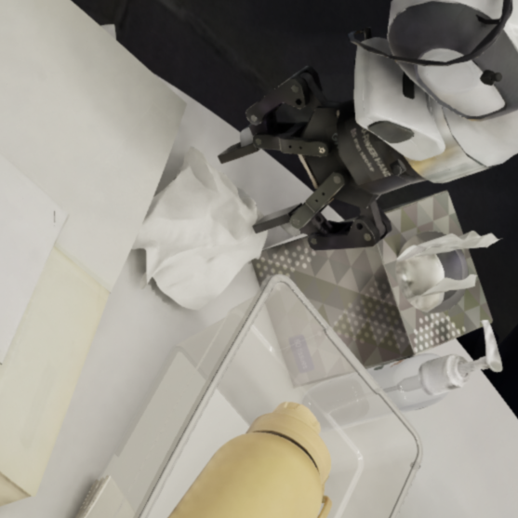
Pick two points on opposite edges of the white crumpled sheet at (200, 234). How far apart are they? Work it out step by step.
Real span ~ 9.9 cm
Endpoints: (161, 289), (236, 186)
Apparent span = sqrt((236 - 161)**2 + (289 - 186)**2) = 127 px
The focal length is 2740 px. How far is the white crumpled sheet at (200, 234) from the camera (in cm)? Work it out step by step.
Depth = focal length * real span / apparent span = 2740 * 9.9 / 127 = 213.6 cm
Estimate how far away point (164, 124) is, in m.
2.086
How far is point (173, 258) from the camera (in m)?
2.092
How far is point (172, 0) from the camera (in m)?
3.335
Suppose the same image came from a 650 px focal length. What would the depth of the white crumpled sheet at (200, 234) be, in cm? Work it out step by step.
Depth = focal length * real span / apparent span = 650 * 9.9 / 127 = 50.7 cm
